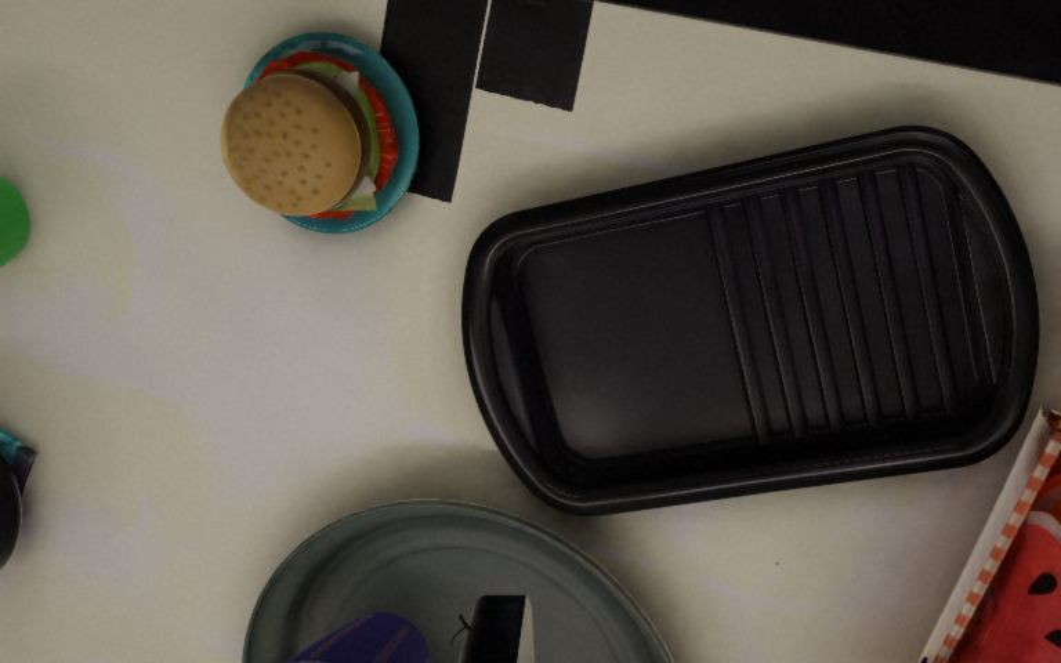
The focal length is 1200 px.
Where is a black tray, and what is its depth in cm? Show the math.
Position in the image: (708, 361)
Edges: (475, 397), (1034, 273)
Span in the image = sqrt((1034 - 475)^2 + (397 - 273)^2) = 573 px
True span ≈ 25.8 cm
Depth = focal length * true span / span in the image = 1200 * 25.8 / 573 = 54.0 cm
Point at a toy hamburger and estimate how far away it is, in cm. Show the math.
Position in the image: (337, 144)
Edges: (228, 106), (393, 168)
Span in the image = sqrt((393 - 228)^2 + (168 - 106)^2) = 176 px
True span ≈ 8.2 cm
Depth = focal length * true span / span in the image = 1200 * 8.2 / 176 = 55.9 cm
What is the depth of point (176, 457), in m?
0.68
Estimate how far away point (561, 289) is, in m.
0.59
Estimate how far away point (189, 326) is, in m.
0.66
